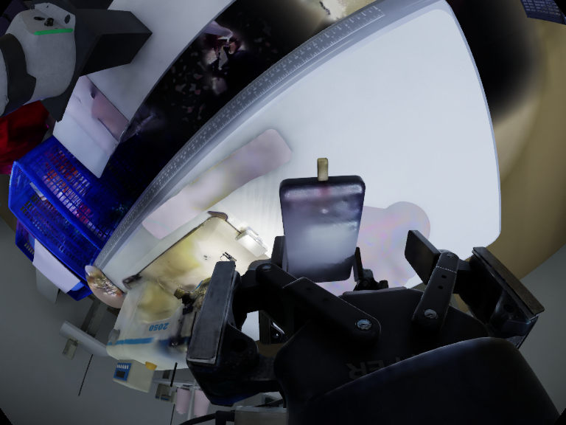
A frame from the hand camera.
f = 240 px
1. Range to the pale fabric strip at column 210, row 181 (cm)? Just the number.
36.7
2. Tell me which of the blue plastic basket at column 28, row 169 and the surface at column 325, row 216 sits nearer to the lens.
surface at column 325, row 216
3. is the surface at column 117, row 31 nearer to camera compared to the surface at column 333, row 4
yep
